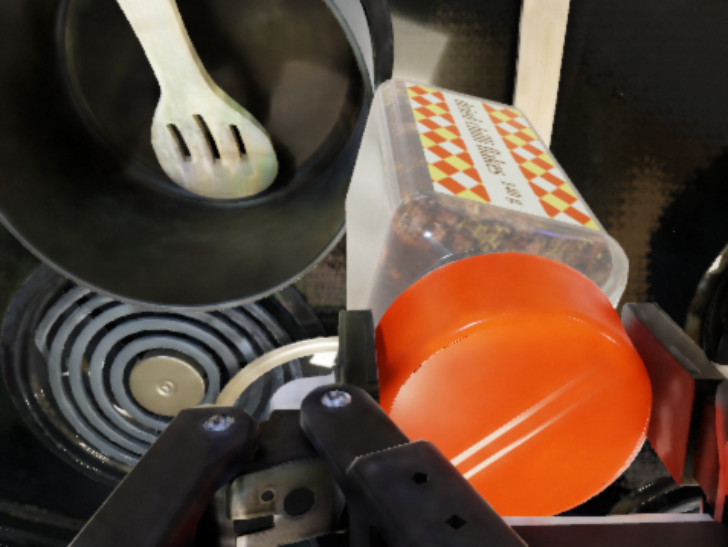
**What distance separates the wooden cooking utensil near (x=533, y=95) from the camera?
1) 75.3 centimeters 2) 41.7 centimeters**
2

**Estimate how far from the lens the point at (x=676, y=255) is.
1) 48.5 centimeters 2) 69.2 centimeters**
1

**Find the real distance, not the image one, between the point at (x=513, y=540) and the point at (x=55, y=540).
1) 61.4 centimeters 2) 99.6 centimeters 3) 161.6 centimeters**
1

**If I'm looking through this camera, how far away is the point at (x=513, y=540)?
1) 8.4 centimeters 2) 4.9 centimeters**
1

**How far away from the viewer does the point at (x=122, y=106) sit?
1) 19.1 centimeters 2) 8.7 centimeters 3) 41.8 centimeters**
3

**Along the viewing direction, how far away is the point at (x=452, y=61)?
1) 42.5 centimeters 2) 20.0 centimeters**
1

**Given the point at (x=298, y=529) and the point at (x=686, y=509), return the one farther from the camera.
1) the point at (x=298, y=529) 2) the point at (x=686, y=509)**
2

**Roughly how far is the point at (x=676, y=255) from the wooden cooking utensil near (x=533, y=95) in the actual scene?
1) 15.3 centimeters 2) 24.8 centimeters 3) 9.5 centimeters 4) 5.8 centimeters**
1

